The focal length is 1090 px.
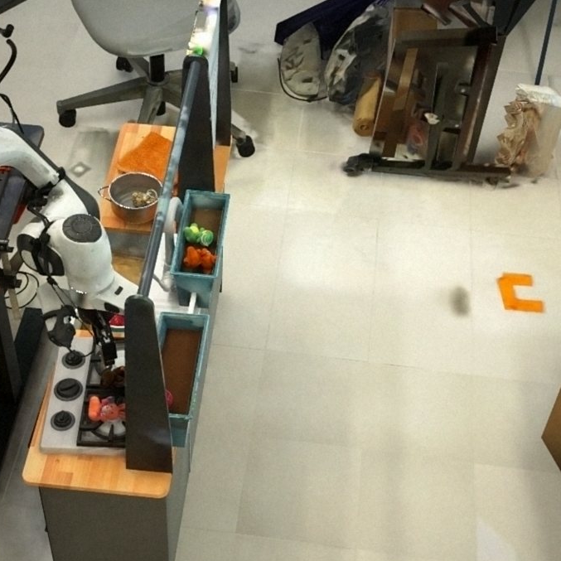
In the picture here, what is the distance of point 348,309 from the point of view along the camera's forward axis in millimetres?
3263

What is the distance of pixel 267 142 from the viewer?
3.77 metres

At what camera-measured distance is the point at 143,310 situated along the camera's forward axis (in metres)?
1.81

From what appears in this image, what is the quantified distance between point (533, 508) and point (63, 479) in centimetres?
129.4

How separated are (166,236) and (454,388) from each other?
3.583ft

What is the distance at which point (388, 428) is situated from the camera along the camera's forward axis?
2.97 meters

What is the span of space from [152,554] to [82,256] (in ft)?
2.64

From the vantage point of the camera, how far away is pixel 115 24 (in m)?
3.31

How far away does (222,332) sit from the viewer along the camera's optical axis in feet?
10.42

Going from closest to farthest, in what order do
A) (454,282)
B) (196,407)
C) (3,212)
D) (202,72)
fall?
(202,72), (3,212), (196,407), (454,282)

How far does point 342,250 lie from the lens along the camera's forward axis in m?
3.43

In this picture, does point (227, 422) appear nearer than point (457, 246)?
Yes

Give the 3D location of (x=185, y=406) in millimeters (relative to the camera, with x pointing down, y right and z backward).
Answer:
(245, -185, -2117)

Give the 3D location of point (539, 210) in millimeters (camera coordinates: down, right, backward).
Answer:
(-234, 861, -3609)

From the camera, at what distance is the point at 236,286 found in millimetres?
3304

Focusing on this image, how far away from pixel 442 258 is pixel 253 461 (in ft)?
3.19
